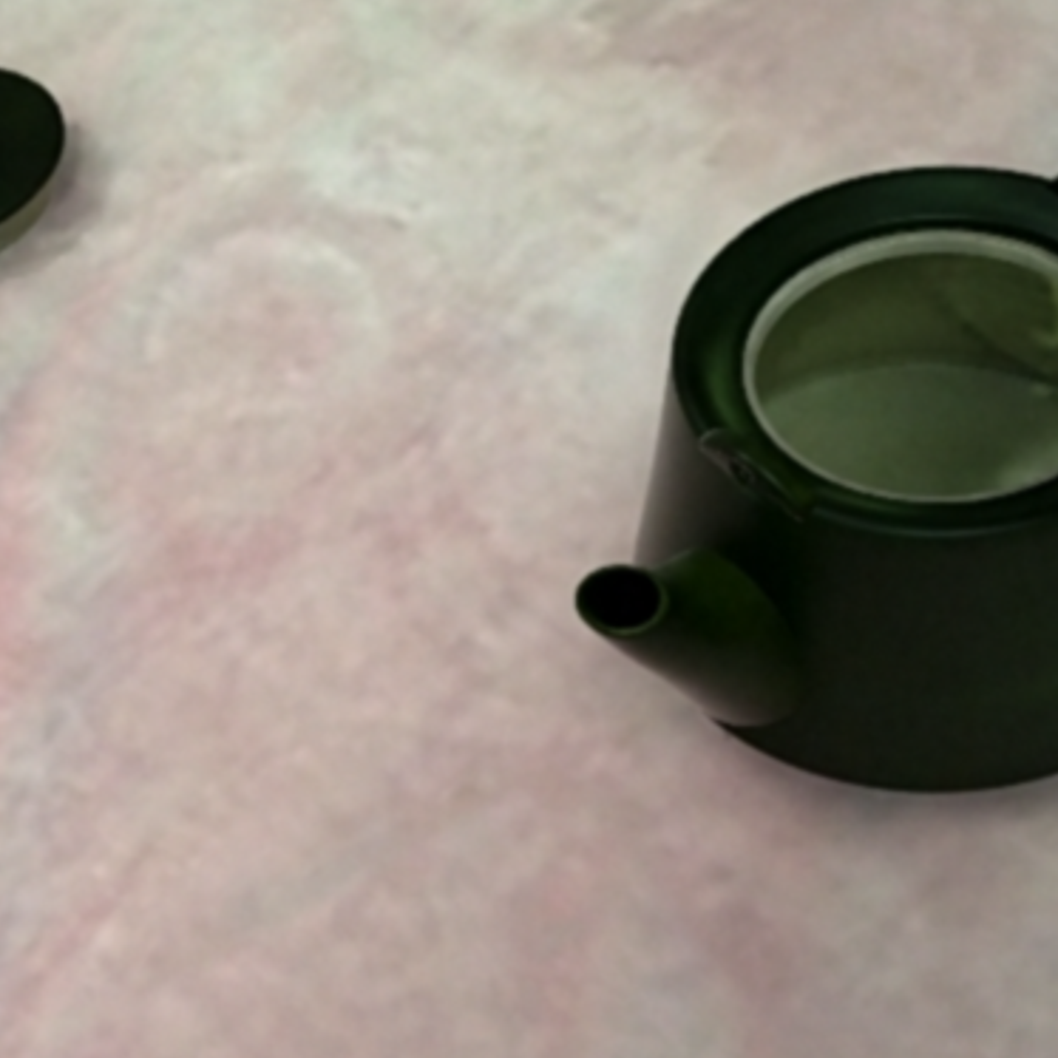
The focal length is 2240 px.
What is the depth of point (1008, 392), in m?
0.398
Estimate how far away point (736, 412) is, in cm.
34.2
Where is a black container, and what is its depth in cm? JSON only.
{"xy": [909, 554], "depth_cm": 32.1}
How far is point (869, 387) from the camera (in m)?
0.405
